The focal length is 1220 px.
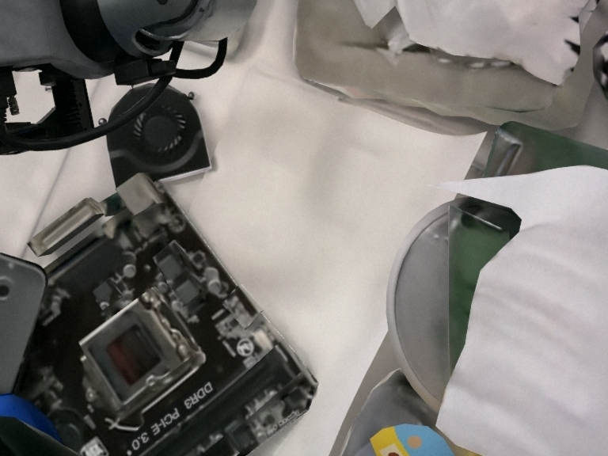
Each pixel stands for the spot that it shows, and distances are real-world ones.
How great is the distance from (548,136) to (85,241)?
307 mm

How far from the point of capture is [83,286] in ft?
2.629

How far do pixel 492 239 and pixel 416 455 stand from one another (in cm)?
12.2

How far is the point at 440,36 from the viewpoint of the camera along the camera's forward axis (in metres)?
0.750

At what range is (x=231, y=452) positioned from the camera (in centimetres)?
75.0

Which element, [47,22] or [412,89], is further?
[412,89]

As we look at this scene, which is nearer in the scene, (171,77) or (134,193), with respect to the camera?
(171,77)

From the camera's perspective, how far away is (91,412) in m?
0.787

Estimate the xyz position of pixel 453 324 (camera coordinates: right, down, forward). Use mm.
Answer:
(79, 51, 646)

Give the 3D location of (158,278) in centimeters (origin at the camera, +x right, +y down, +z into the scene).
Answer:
(-9.5, 3.3, 79.3)

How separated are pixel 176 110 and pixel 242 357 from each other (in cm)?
17.2

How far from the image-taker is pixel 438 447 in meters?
0.638

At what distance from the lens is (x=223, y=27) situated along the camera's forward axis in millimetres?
599

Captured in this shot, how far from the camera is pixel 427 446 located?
639 millimetres

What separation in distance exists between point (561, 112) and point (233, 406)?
273 mm

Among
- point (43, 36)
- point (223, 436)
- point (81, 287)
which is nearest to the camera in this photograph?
point (43, 36)

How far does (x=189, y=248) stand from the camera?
0.792 m

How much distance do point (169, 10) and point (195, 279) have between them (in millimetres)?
243

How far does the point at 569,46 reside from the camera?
0.726 meters

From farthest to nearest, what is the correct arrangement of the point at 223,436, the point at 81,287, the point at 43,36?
1. the point at 81,287
2. the point at 223,436
3. the point at 43,36

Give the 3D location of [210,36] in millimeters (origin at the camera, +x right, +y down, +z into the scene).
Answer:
(-47, -95, 605)

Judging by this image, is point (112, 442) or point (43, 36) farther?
point (112, 442)

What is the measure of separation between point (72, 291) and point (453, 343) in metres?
0.282
